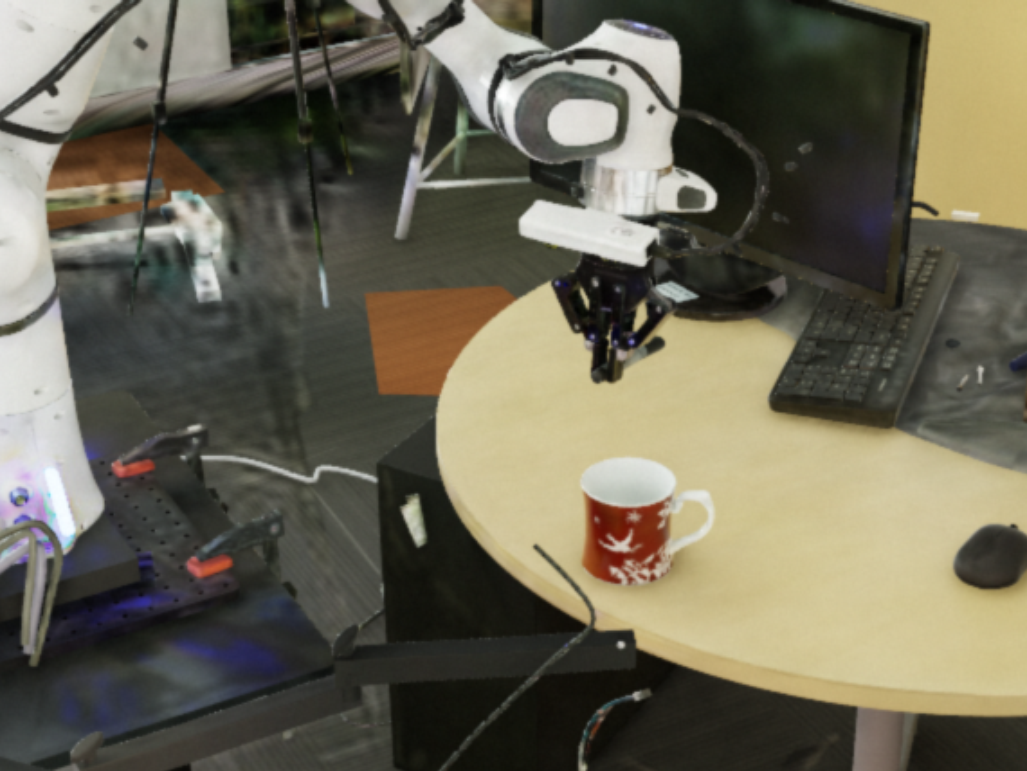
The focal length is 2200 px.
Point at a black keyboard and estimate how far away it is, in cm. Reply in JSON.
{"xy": [824, 377], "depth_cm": 244.5}
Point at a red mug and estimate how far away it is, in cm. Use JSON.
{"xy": [642, 537], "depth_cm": 210.7}
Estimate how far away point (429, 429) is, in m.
2.880
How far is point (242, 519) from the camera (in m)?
3.627
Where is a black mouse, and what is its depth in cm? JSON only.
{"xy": [1002, 562], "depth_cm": 211.1}
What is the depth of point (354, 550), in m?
3.538
